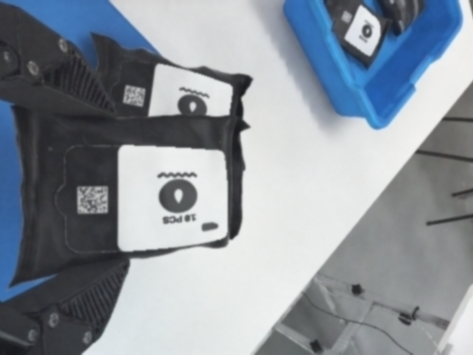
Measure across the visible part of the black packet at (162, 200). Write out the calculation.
Physical span ≈ 12.8 cm
Edges: (20, 197), (242, 202)
Span in the image = √((242 − 20)² + (202 − 197)²) = 222 px
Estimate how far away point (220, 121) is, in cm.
20.3
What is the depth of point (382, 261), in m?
1.90
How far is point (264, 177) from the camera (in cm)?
45.7
